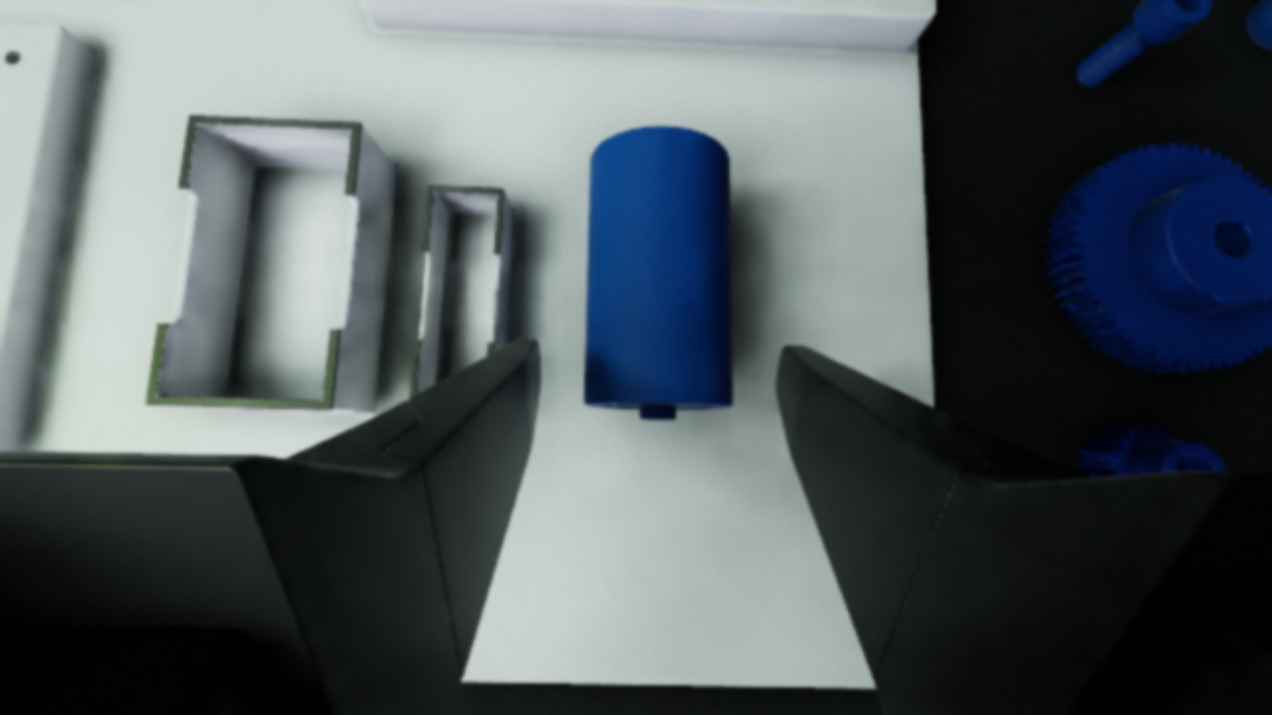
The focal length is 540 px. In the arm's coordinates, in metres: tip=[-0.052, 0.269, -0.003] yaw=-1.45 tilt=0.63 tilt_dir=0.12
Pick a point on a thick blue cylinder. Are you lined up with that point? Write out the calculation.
Thick blue cylinder: at (642, 219)
Where the gripper would land if it went straight down: (651, 380)
Gap right in the picture: about -0.004 m
Gap up in the picture: about 0.030 m
Picture right, in the arm's axes = (cos(yaw), sin(yaw)) = (cos(-1.45), sin(-1.45)) = (0.121, -0.993)
Picture up, in the arm's axes = (-sin(yaw), cos(yaw)) = (0.993, 0.121)
Move = gap right * picture right + gap up * picture up = -0.004 * (0.121, -0.993) + 0.030 * (0.993, 0.121) = (0.029, 0.008) m
Target = tip + move = (-0.052, 0.269) + (0.029, 0.008) = (-0.023, 0.277) m
Length of the move = sqrt(0.029^2 + 0.008^2) = 0.030 m
Lined up (within 0.02 m)? 0.030 >= 0.02, so no
